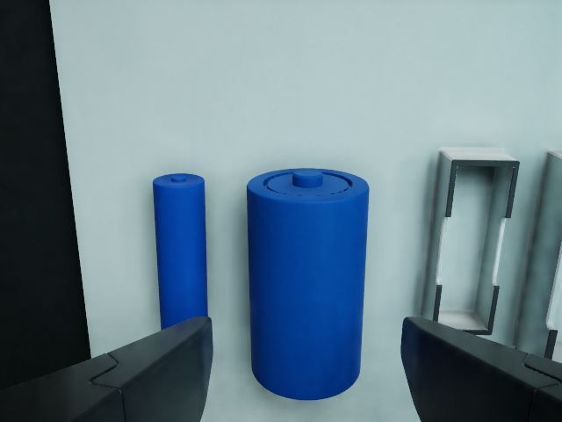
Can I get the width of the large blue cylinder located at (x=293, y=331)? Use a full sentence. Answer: Width-wise, the large blue cylinder located at (x=293, y=331) comes in at 0.031 m.
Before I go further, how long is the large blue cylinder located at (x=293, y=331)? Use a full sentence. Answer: Measured end to end, the large blue cylinder located at (x=293, y=331) is approximately 0.063 m.
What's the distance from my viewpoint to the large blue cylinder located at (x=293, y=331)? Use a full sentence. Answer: The large blue cylinder located at (x=293, y=331) lies at roughly 0.140 m from the camera.
